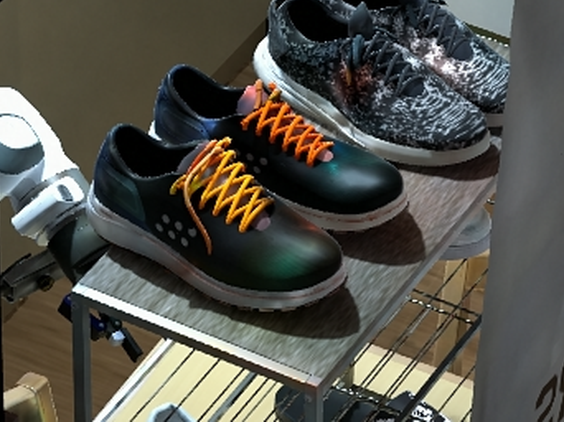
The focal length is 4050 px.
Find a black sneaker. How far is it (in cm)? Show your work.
Location: (350, 75)
Edge pixels: (268, 19), (484, 150)
Span in pixels = sqrt((484 - 268)**2 + (150 - 19)**2) = 253 px
Actual span ~ 28.6 cm
Depth = focal length * actual span / span in pixels = 4050 * 28.6 / 253 = 457.8 cm
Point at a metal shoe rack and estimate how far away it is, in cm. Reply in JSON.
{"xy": [452, 193], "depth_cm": 440.6}
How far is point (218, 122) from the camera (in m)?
4.351
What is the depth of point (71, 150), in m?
6.303
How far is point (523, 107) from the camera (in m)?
3.350
